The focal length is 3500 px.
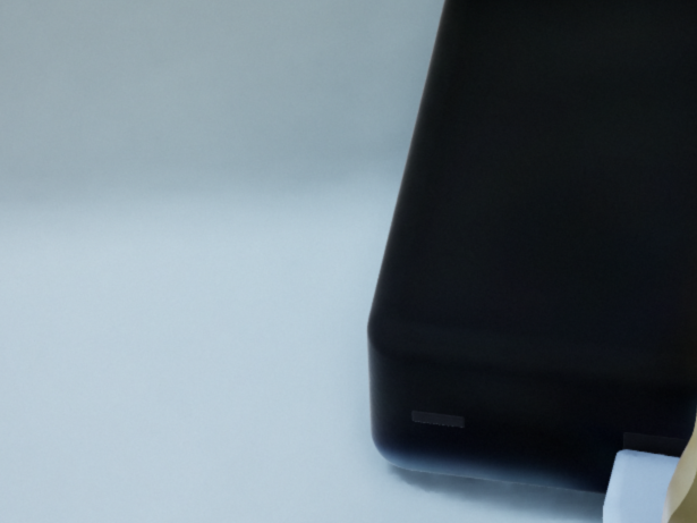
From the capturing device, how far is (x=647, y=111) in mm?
596

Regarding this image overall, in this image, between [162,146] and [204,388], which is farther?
[162,146]

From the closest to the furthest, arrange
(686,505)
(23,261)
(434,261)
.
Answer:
(686,505)
(434,261)
(23,261)

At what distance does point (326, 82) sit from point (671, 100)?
8.2cm

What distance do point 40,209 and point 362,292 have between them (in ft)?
0.204

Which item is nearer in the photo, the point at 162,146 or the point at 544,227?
the point at 544,227

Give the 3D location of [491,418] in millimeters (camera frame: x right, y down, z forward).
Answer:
(23, 26, 572)

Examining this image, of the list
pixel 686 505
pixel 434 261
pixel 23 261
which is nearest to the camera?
pixel 686 505

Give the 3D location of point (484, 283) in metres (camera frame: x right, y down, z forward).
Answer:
(0.022, 0.004, 0.571)

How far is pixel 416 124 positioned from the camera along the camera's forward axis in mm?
599

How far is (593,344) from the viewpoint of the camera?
56.1cm

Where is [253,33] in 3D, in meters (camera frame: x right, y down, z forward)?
(-0.018, -0.043, 0.664)

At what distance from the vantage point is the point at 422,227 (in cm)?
58.0

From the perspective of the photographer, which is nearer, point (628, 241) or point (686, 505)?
point (686, 505)

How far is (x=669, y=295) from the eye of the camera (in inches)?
22.36

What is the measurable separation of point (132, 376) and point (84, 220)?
3.8 cm

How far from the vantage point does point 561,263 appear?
0.573m

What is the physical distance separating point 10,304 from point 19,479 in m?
0.040

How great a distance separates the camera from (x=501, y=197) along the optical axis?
22.98 inches

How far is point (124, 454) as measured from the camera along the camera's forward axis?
595 mm

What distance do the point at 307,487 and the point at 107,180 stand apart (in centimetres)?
8.1

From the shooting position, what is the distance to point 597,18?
2.008ft

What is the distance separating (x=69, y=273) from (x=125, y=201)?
0.065ft
